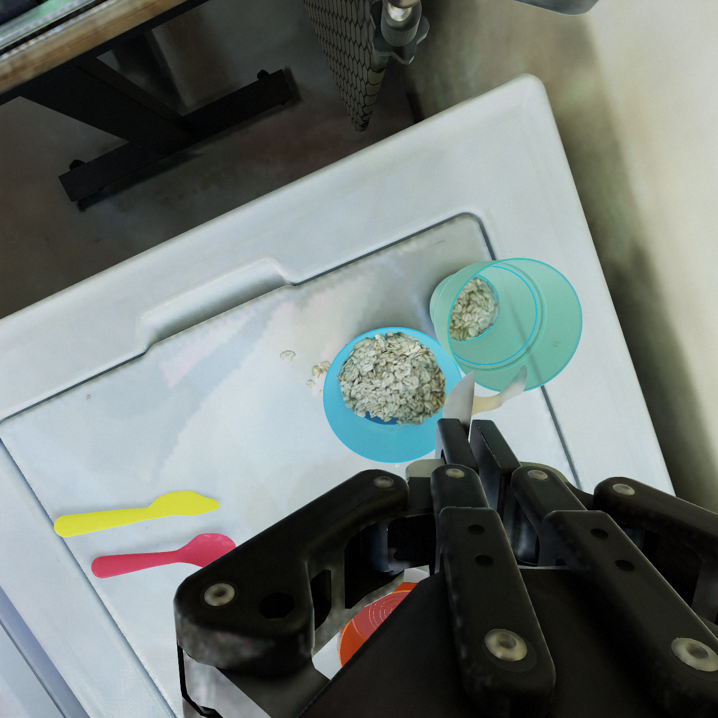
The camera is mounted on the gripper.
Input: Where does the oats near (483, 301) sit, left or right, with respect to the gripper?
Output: Right
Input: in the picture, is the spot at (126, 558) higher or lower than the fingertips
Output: Lower
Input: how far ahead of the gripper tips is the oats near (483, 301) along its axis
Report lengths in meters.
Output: 0.279 m
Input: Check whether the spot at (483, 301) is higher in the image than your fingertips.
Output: Yes
